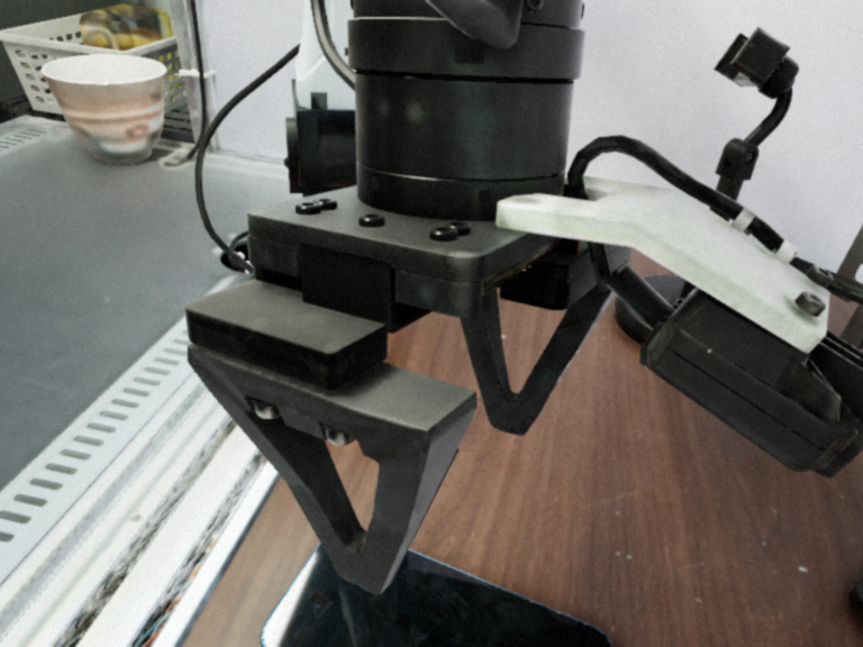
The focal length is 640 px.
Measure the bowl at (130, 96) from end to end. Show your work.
True size ≈ 11.9 cm
Opposite edges: (98, 159), (105, 53)
Apparent size = sqrt((105 - 98)^2 + (159 - 53)^2) = 106 px
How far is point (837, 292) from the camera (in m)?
0.157
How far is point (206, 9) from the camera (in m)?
0.679
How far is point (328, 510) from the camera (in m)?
0.168
